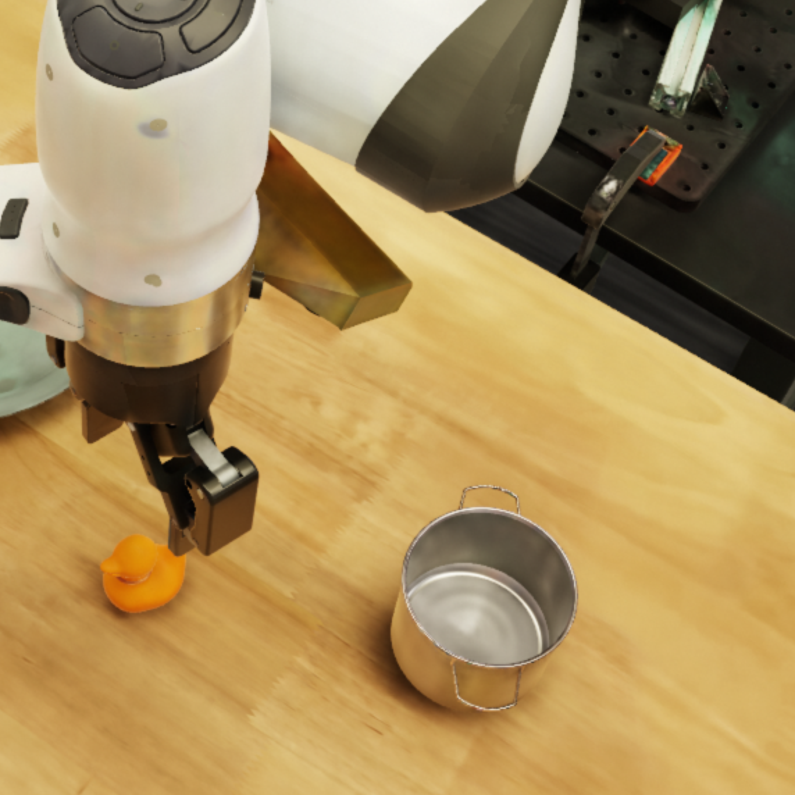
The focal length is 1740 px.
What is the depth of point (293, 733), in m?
0.949
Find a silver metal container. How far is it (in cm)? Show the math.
Position in the image: (457, 616)
Edges: (407, 676), (551, 538)
Size in the image = sqrt((551 - 407)^2 + (676 - 538)^2) = 199 px
Real size: about 11.1 cm
Depth = focal length * real size / size in the image = 1740 * 11.1 / 199 = 97.1 cm
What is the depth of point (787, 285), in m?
1.167
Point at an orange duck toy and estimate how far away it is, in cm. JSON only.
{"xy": [141, 577], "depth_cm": 96.2}
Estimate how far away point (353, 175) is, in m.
1.183
